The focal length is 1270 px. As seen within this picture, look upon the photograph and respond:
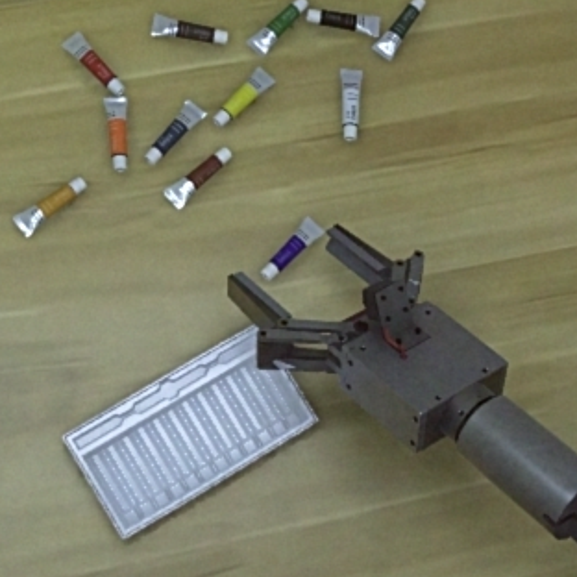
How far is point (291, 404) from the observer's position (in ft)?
3.380

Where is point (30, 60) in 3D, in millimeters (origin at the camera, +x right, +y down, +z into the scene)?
(-216, -191, 1077)

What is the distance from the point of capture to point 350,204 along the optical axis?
1084 millimetres

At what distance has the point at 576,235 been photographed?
3.623 feet

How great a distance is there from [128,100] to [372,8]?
0.232m

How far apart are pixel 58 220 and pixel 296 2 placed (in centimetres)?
28.1

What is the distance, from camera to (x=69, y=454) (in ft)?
3.285

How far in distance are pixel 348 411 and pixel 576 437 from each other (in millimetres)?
194

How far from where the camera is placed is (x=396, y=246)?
108.0 centimetres

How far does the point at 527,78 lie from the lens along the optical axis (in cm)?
113.5

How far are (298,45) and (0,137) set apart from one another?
0.267m

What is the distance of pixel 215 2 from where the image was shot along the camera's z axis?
3.649ft

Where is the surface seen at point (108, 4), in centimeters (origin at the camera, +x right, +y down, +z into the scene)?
(-15.4, -24.2, 109.9)

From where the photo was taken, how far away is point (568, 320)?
3.557ft
